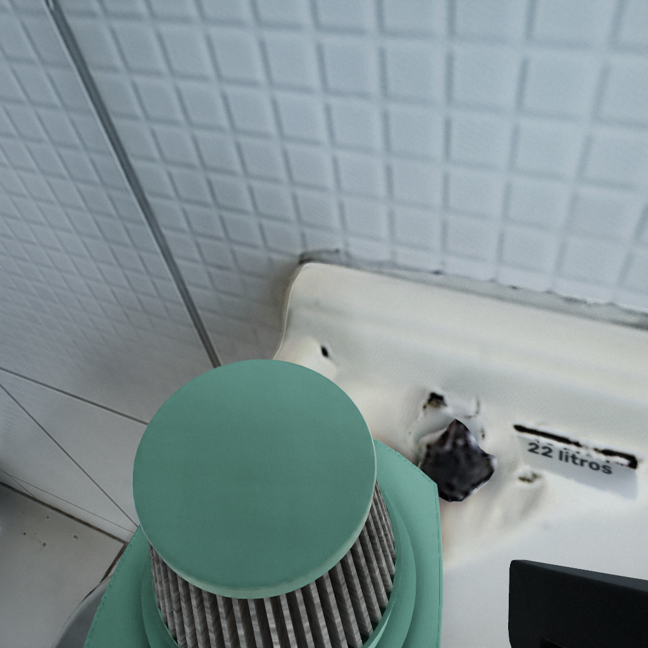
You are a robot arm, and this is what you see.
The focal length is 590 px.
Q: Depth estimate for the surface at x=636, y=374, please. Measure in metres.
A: 0.201 metres
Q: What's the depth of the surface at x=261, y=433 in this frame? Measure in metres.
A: 0.119 metres
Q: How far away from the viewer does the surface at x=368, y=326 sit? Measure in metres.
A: 0.241 metres
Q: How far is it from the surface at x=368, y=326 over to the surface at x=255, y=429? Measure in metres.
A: 0.128 metres
